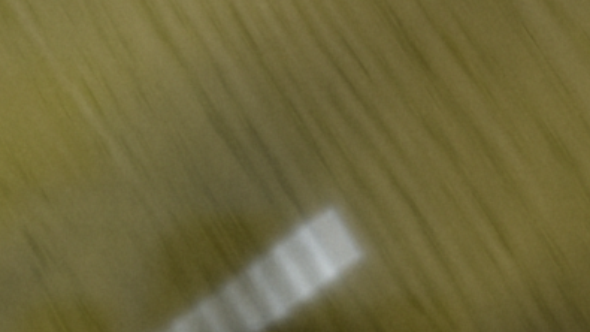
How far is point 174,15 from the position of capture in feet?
0.48

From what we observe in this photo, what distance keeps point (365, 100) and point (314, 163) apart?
0.066ft

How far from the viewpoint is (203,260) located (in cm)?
13.8

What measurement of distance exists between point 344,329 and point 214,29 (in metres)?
0.08

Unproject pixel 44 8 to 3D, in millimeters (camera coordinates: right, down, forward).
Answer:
(-62, -39, 143)

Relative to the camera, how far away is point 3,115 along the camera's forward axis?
0.451 ft

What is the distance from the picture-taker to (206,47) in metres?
0.15

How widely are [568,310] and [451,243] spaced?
0.105ft

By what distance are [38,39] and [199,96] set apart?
42 mm

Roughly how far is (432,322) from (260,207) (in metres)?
0.05

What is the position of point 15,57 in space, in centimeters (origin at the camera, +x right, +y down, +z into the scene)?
(-6.8, -2.6, 14.0)

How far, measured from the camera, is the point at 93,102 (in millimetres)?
141

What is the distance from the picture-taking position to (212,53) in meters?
0.15

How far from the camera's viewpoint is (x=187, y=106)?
0.14 meters

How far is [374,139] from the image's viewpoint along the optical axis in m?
0.15

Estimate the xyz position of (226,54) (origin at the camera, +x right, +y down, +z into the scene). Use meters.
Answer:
(-0.017, -0.027, 0.146)

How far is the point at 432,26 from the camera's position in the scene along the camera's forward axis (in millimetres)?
154
